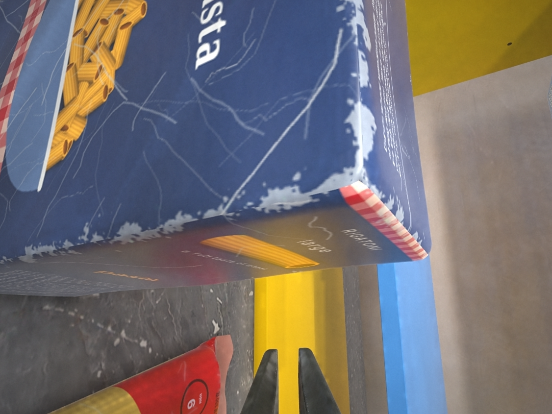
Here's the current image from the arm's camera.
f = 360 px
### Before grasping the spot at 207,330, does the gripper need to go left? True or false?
true

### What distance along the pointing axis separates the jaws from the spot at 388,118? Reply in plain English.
0.016 metres along the approach axis.

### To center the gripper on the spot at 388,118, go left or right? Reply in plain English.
Hmm, right.

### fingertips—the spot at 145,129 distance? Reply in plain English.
The spot at 145,129 is 0.072 metres away.

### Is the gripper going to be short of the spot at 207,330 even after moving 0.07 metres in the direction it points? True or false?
true

